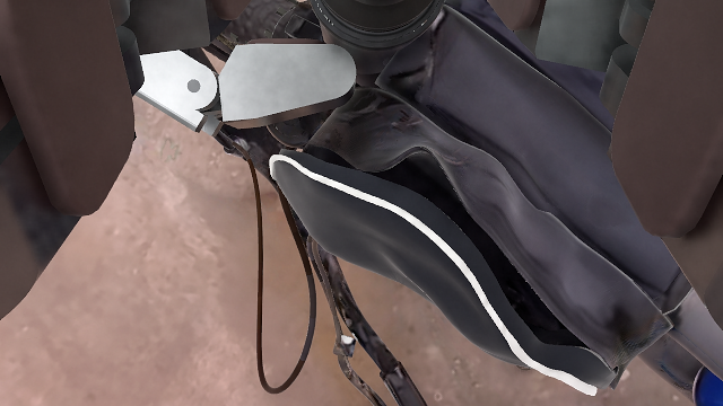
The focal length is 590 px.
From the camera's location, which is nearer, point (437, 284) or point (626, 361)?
point (437, 284)

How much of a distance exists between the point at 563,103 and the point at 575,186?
36 mm

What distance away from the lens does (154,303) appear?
113.8 centimetres

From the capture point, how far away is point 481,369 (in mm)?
973

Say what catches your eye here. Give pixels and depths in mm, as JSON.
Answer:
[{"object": "thin bicycle cable", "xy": [321, 268], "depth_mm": 568}]

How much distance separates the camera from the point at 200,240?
1.14 m

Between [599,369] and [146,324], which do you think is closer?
[599,369]

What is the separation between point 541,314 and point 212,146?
3.005 feet

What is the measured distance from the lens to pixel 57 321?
117.0 centimetres

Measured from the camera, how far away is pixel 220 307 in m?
1.12

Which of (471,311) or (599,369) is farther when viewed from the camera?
(599,369)

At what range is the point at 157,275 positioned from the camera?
3.765ft

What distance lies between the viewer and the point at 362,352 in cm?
102.2

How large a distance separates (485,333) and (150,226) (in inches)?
41.38

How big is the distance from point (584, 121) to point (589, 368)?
102 millimetres

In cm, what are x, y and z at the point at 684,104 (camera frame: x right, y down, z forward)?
(3.4, -1.1, 6.3)

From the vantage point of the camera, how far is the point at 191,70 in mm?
221

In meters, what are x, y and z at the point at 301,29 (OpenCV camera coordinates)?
(-0.042, -0.121, 0.412)
